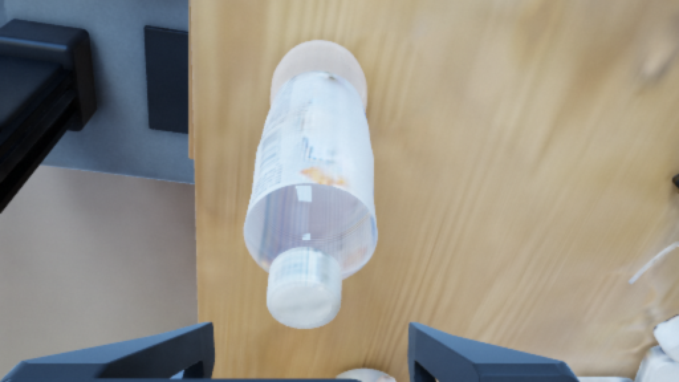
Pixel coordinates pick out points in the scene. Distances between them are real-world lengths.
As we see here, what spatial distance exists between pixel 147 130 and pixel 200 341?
37.49 inches

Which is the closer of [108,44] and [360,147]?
[360,147]

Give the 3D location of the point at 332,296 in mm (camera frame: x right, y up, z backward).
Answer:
(-3, -40, -208)

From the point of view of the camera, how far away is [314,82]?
306 mm

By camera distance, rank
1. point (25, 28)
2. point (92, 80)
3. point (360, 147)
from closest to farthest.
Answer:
point (360, 147), point (25, 28), point (92, 80)

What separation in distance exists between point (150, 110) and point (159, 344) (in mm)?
950

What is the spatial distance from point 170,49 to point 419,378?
2.924ft

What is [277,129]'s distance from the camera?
10.71 inches

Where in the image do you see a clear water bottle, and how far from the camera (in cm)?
[325, 135], 25.9 cm

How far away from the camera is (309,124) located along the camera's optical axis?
0.873ft

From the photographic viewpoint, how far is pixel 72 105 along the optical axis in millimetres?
919

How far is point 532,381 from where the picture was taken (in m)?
0.101

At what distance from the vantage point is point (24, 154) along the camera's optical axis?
0.757m

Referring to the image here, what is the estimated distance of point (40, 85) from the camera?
0.813 metres

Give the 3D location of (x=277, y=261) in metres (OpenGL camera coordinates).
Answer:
(-0.024, -0.028, -0.216)

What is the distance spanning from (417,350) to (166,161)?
0.999 metres

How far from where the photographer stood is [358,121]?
11.44 inches

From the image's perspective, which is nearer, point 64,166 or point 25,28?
point 25,28
